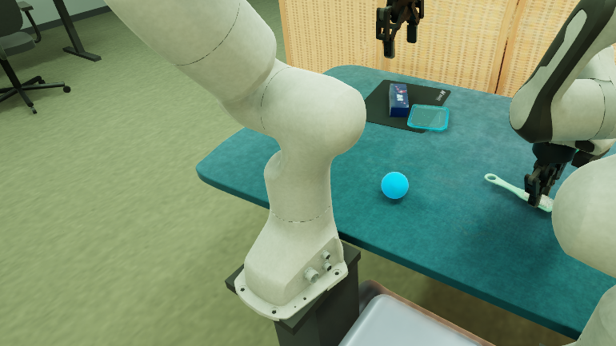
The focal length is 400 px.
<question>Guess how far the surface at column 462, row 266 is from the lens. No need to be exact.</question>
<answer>76 centimetres.</answer>
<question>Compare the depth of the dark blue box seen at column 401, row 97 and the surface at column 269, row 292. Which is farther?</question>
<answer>The dark blue box seen at column 401, row 97.</answer>
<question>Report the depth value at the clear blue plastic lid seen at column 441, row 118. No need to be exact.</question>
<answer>118 centimetres.</answer>
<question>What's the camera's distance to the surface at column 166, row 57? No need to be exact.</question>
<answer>43 centimetres.</answer>
